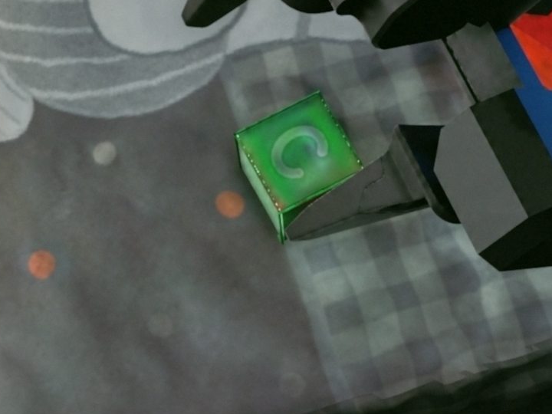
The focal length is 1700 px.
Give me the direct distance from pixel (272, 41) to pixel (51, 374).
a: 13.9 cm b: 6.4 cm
a
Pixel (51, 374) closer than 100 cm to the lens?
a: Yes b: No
a
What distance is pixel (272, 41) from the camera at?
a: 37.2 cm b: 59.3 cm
b
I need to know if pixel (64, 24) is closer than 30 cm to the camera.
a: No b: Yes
a
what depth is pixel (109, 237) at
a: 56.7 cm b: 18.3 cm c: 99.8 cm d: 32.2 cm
a
